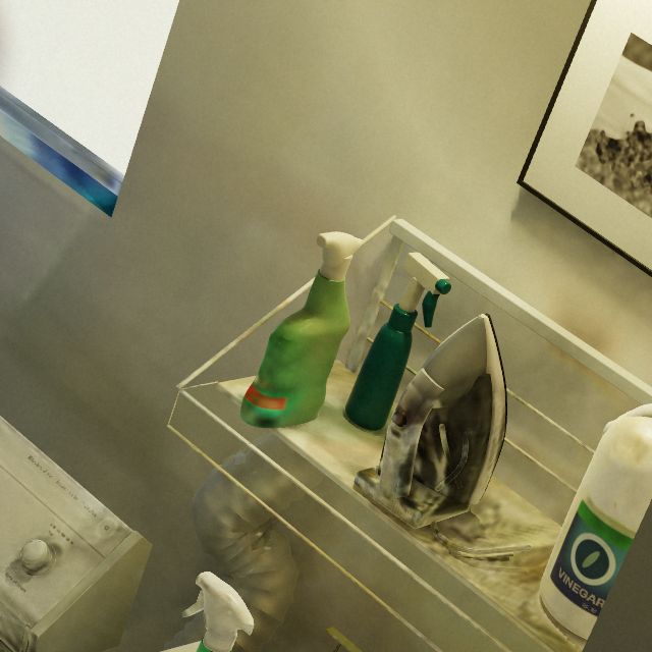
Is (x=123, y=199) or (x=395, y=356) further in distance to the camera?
(x=123, y=199)

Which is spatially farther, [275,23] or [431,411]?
[275,23]

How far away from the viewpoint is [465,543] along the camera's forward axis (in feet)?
8.43

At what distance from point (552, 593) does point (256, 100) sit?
2.666 feet

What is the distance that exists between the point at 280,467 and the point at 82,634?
0.37 m

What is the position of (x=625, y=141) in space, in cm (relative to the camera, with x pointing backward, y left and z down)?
(-254.7, -33.3, -20.6)

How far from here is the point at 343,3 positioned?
9.259ft

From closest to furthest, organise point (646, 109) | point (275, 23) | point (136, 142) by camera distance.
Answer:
point (646, 109)
point (275, 23)
point (136, 142)

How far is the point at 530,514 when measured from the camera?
267.8cm

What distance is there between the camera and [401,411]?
251.3 cm

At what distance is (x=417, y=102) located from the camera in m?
2.76

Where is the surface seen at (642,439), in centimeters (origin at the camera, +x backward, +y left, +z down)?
(-238.9, -33.1, 11.9)

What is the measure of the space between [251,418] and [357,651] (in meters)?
0.37

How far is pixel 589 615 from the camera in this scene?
8.022 feet

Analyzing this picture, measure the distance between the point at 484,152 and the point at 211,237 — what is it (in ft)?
1.54

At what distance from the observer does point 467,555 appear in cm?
253.7

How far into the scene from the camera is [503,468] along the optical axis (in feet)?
8.95
